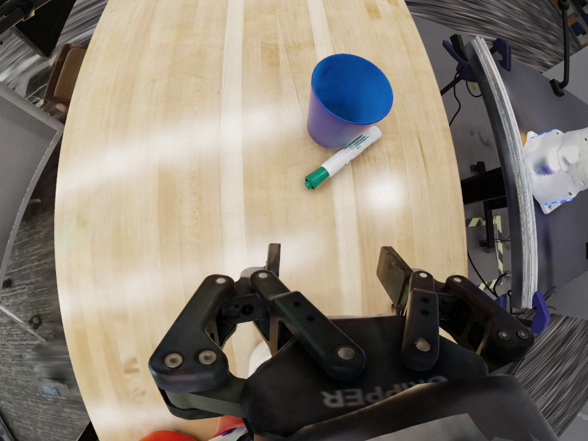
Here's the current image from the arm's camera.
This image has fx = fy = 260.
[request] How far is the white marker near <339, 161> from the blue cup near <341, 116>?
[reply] The distance from the white marker near <339, 161> to the blue cup near <341, 116> is 6.8 centimetres.
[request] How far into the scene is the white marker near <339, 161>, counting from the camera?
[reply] Relative to the camera, the white marker near <339, 161> sits at a depth of 29.5 centimetres.
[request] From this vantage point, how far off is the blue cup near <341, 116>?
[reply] From the viewpoint of this photo, the blue cup near <341, 116> is 31.5 centimetres away.
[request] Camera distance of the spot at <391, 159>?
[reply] From the lens, the spot at <391, 159> is about 32.3 centimetres away.
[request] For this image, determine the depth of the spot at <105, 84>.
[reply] The spot at <105, 84> sits 28.6 centimetres from the camera.
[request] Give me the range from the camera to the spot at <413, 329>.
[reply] The estimated depth of the spot at <413, 329> from the camera is 7.6 centimetres.
